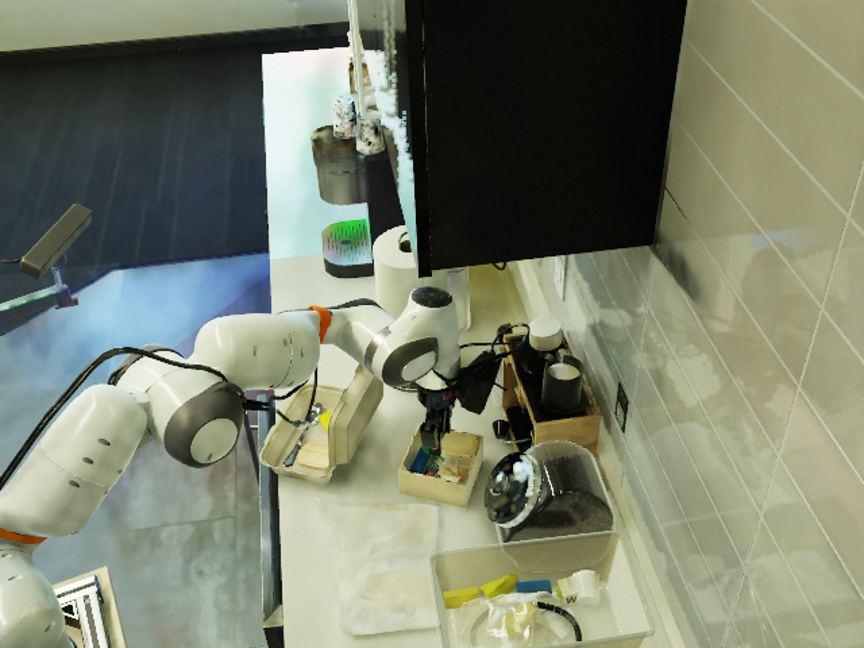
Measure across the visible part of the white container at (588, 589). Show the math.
True size: about 5.9 cm
Edge pixels: (584, 569), (592, 605)
Size in the image = sqrt((592 - 584)^2 + (605 - 569)^2) = 37 px
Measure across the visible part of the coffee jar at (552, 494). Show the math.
True size: about 16.0 cm
Edge pixels: (546, 441), (557, 537)
Size in the image = sqrt((557 - 546)^2 + (537 - 441)^2) = 97 px
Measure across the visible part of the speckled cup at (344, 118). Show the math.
True size: about 9.7 cm
Edge pixels: (344, 96), (344, 139)
Size in the image = 139 - 96 = 43 px
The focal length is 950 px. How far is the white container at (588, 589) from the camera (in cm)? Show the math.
Depth = focal length * true size / size in the image = 950 * 5.9 / 37 = 151.5 cm
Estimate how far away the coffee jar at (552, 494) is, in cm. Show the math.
Depth = focal length * true size / size in the image = 950 * 16.0 / 97 = 156.7 cm
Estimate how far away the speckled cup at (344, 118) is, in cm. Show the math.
Depth = focal length * true size / size in the image = 950 * 9.7 / 43 = 214.3 cm
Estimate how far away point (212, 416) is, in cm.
122.5
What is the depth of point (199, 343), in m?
1.302
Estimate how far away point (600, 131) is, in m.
1.222
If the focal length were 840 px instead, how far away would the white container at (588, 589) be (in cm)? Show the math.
Depth = focal length * true size / size in the image = 840 * 5.9 / 37 = 133.9 cm
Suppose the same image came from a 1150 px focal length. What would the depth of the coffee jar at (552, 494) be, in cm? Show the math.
Depth = focal length * true size / size in the image = 1150 * 16.0 / 97 = 189.7 cm
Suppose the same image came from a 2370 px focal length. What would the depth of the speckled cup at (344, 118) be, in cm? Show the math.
Depth = focal length * true size / size in the image = 2370 * 9.7 / 43 = 534.6 cm
